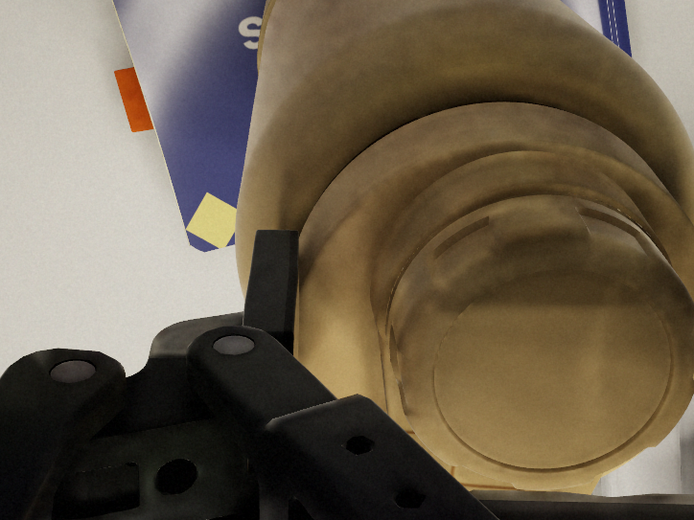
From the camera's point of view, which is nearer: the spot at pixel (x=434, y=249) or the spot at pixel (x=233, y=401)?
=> spot at pixel (x=233, y=401)
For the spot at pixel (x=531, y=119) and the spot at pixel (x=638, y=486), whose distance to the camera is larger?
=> spot at pixel (x=638, y=486)
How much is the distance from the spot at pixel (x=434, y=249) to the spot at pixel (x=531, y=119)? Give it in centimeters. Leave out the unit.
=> 3.4
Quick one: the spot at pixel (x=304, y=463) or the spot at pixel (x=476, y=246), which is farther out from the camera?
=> spot at pixel (x=476, y=246)
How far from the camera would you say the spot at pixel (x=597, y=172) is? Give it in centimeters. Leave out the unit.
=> 14.6
